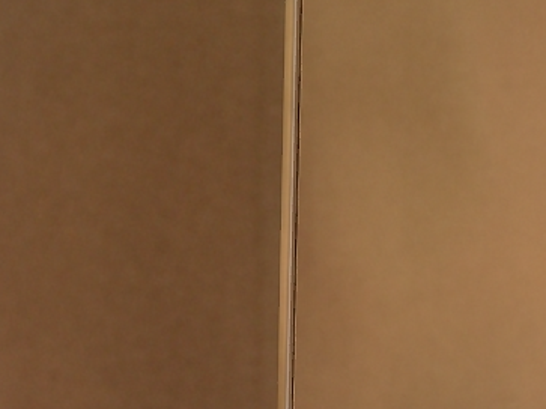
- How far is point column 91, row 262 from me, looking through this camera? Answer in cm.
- Approximately 17.4 centimetres
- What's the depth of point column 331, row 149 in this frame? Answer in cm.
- Approximately 12.9 centimetres
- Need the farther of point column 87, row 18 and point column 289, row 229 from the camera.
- Point column 87, row 18
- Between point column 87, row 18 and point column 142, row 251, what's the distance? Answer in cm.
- Approximately 4.2 centimetres
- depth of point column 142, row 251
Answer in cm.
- Approximately 15.6 centimetres
